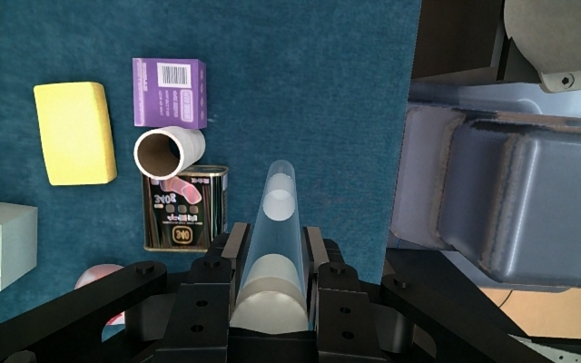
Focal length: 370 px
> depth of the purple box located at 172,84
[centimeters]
38.2 cm
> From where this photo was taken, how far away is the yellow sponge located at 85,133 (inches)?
15.8 in
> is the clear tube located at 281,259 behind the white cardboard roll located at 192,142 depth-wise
no
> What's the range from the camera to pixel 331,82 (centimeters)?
42.8 cm
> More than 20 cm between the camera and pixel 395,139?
yes
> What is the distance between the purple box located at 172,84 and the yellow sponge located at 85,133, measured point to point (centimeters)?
11.2 cm
